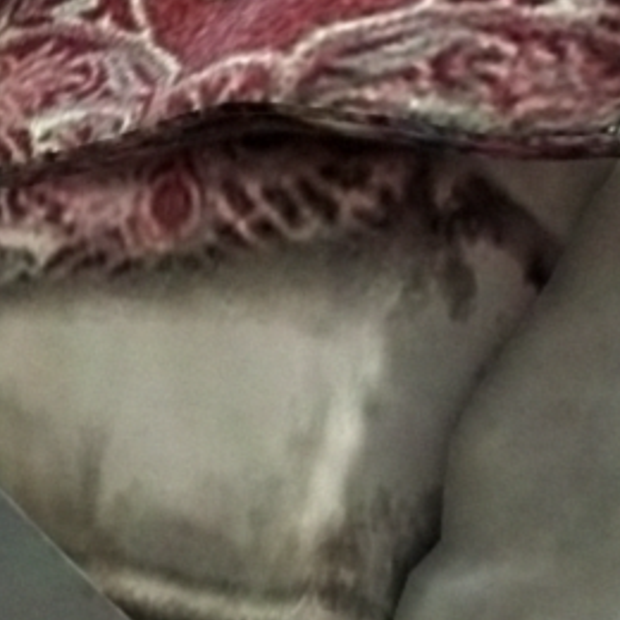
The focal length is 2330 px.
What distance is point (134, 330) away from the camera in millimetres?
558

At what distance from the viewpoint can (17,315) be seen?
582 mm

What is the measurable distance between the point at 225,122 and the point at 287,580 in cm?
10.7

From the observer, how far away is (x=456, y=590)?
0.511 meters

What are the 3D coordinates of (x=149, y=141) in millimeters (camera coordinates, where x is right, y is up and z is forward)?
(-37, 39, 541)

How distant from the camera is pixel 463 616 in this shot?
51.1cm

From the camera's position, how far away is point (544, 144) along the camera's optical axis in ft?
1.603

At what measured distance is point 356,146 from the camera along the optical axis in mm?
515

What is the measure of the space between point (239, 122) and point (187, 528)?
0.346 feet

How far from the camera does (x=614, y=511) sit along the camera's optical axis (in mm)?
505

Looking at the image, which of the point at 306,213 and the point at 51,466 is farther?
the point at 51,466

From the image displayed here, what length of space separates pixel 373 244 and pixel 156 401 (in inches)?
3.03

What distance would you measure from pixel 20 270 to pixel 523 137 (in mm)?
149

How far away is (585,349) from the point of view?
20.36 inches

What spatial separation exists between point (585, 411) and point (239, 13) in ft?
0.400

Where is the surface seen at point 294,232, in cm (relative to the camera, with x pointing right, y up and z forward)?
(-0.3, 1.7, 52.2)

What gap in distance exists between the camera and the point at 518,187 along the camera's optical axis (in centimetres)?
52.1

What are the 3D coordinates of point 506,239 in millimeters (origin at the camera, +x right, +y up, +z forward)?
(44, 16, 521)
